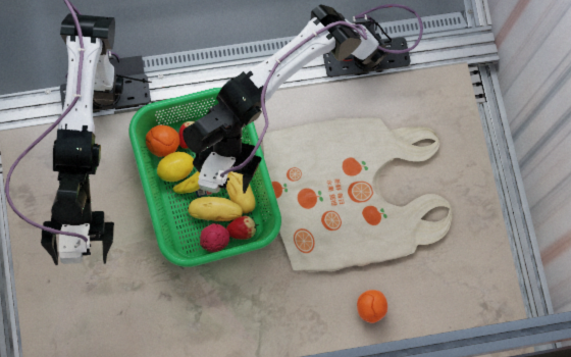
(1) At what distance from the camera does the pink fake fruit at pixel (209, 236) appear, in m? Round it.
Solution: About 2.4 m.
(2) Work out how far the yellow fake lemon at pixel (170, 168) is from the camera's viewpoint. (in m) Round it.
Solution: About 2.5 m.
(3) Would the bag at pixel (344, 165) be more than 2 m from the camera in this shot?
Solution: Yep.
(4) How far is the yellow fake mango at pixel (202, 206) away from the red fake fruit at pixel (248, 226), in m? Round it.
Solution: About 0.1 m.
